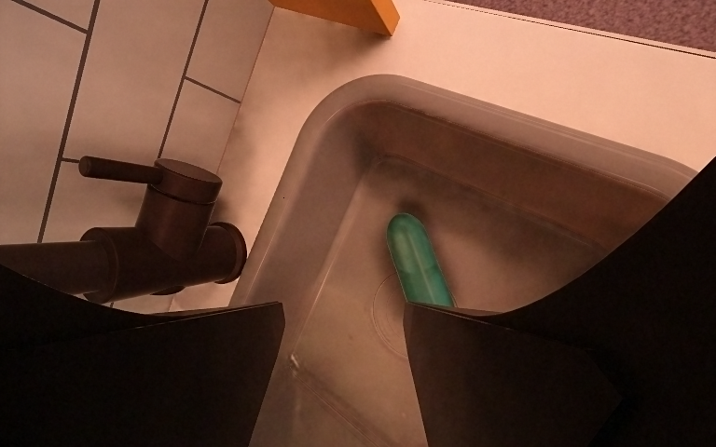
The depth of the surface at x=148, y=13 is 0.13 m.
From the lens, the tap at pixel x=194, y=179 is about 0.13 m away.
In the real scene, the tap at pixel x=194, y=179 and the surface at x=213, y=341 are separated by 0.09 m, point to point.
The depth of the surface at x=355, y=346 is 0.22 m.
